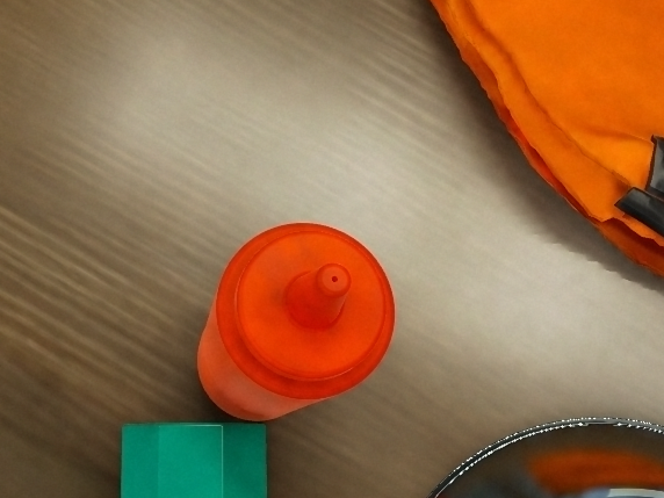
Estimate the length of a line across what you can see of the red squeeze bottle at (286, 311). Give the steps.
Physical size ≈ 3.4 cm
Endpoints: (258, 234), (320, 400)
Size in the image = √((320 − 258)² + (400 − 234)²) = 177 px
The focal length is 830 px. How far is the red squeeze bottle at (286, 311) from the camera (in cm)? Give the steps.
Distance from the camera = focal length × physical size ÷ size in the image = 830 × 3.4 ÷ 177 = 15.9 cm
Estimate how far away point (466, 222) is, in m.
0.252
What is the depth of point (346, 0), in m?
0.267
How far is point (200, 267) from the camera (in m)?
0.249
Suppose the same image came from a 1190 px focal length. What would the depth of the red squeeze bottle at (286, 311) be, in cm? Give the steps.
Distance from the camera = focal length × physical size ÷ size in the image = 1190 × 3.4 ÷ 177 = 22.9 cm
